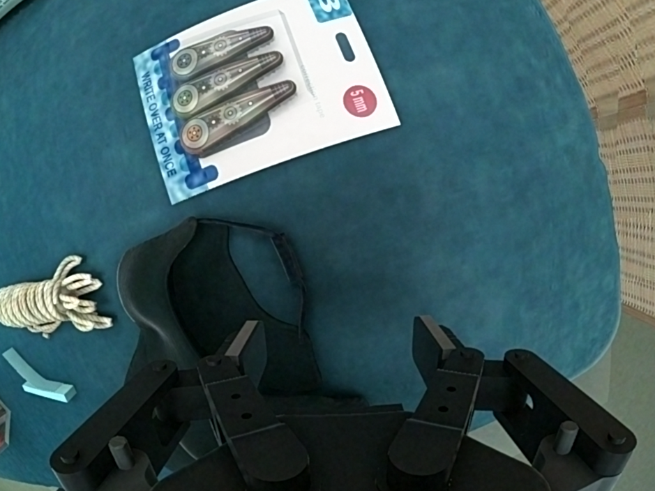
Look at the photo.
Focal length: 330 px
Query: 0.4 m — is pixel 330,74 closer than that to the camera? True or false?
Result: True
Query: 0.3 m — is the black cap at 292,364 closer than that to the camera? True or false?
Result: True
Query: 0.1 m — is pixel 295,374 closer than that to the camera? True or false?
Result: False
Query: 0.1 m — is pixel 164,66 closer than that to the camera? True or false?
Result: False
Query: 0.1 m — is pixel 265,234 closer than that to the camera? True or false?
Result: False
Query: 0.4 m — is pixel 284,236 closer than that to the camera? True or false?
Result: True
